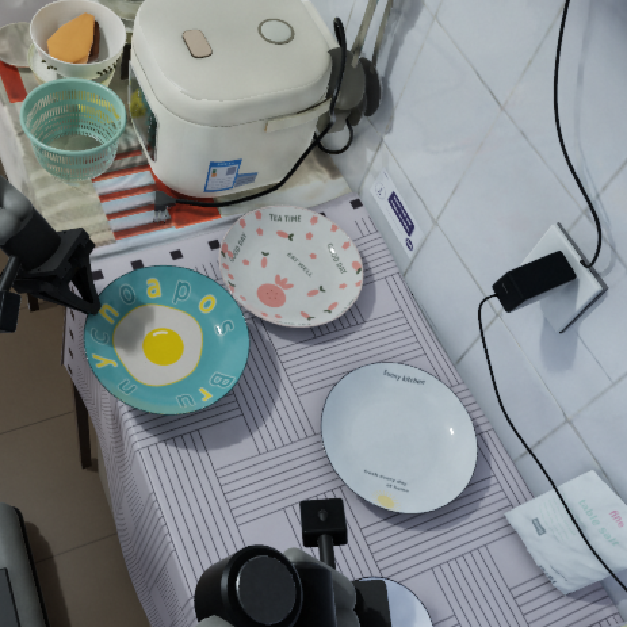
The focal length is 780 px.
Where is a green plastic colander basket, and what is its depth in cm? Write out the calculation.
Pixel: (56, 85)
Edge pixels: (32, 148), (123, 103)
Span in the image = sqrt((123 - 32)^2 + (148 - 103)^2) = 102 px
Actual span ≈ 14.0 cm
Distance from the camera = focal length * actual span / span in the image = 780 * 14.0 / 102 = 107.1 cm
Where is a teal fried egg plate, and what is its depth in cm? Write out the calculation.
Pixel: (159, 336)
Edge pixels: (83, 340), (250, 340)
Span in the image = 250 - 83 = 167 px
Actual span ≈ 19.7 cm
Distance from the camera = focal length * actual span / span in the image = 780 * 19.7 / 167 = 92.0 cm
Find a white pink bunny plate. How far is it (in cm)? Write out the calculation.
Pixel: (298, 266)
Edge pixels: (219, 266), (362, 266)
Span in the image = 362 - 219 = 143 px
Actual span ≈ 19.8 cm
Distance from the camera = focal length * actual span / span in the image = 780 * 19.8 / 143 = 108.0 cm
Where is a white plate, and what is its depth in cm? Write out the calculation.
Pixel: (423, 455)
Edge pixels: (340, 379), (458, 496)
Span in the image = sqrt((458 - 340)^2 + (496 - 379)^2) = 166 px
Actual span ≈ 19.7 cm
Distance from the camera = focal length * actual span / span in the image = 780 * 19.7 / 166 = 92.6 cm
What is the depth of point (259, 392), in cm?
98.7
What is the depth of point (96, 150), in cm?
104.5
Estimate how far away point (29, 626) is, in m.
1.378
